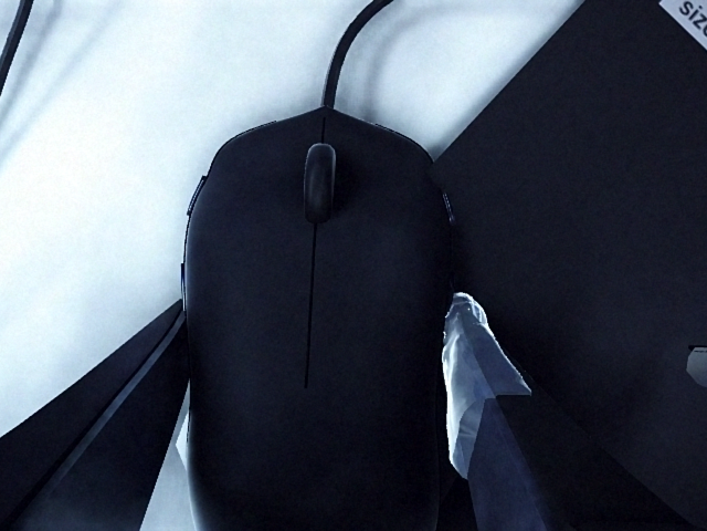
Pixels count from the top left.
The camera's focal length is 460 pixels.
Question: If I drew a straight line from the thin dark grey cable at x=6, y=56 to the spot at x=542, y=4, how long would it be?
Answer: approximately 14.6 cm

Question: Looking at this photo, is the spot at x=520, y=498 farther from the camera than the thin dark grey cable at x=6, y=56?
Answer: no

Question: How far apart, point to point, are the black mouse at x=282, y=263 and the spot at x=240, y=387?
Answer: approximately 2.6 cm

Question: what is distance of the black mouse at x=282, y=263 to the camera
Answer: approximately 9.6 cm

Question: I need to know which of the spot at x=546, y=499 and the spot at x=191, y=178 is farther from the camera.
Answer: the spot at x=191, y=178

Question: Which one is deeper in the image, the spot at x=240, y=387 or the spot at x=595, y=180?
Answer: the spot at x=595, y=180

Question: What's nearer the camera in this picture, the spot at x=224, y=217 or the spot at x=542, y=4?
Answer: the spot at x=224, y=217

